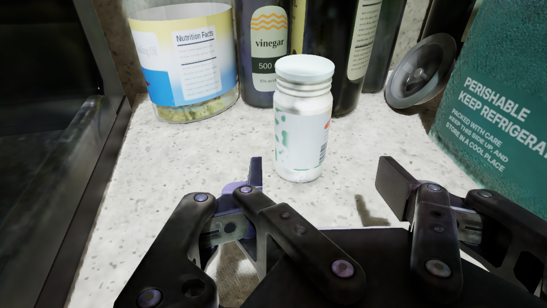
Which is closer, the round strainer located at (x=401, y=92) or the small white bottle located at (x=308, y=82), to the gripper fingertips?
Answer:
the small white bottle
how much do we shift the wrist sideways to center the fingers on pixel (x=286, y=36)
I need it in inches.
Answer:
left by 0.3in
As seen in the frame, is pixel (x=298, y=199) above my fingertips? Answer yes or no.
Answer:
no
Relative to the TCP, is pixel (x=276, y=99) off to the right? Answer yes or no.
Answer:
no
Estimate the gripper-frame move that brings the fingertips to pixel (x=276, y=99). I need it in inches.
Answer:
left by 0.9in, up by 1.3in, forward by 2.0in
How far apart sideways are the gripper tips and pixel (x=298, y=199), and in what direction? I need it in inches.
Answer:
left by 0.2in
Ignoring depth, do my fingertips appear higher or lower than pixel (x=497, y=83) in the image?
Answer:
lower
